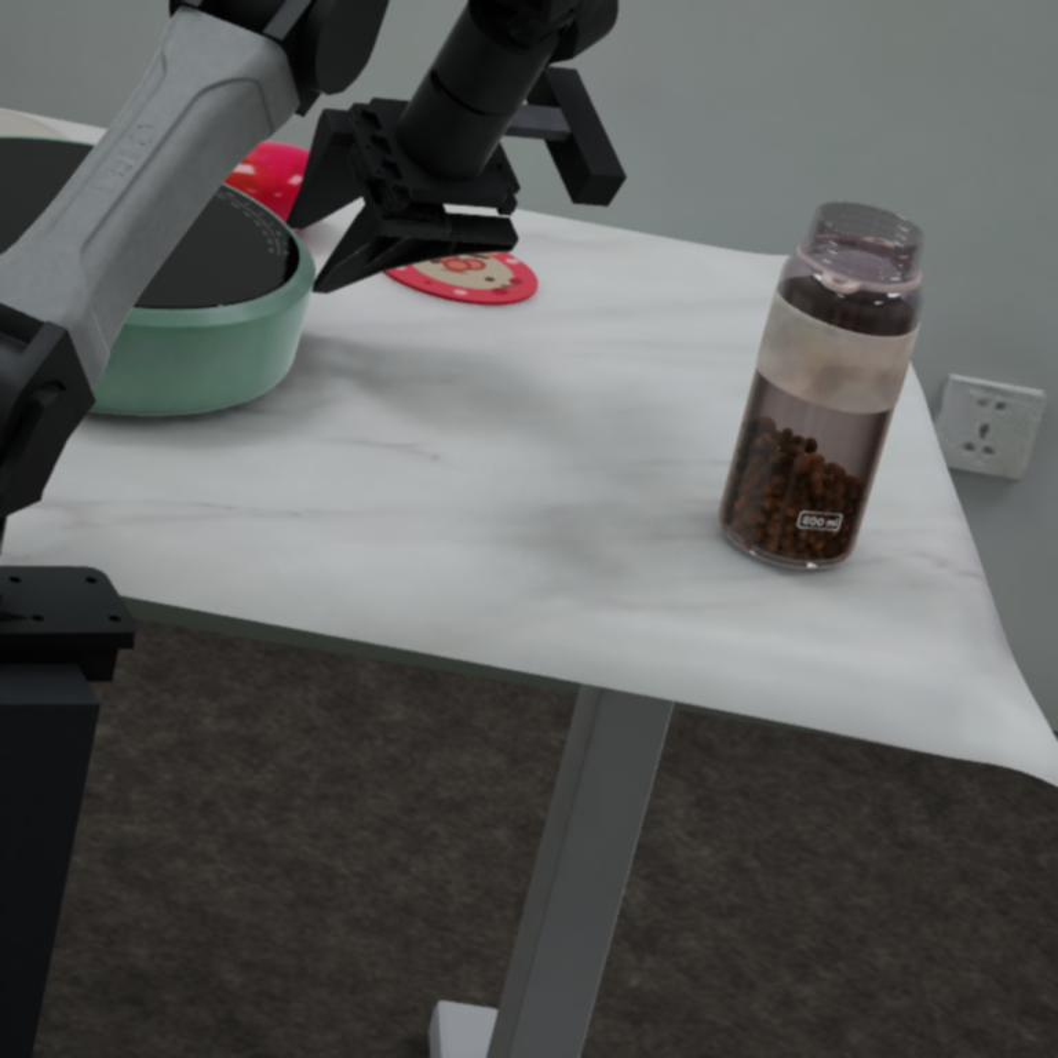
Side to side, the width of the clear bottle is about 0.3 ft.
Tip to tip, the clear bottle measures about 0.7 ft.
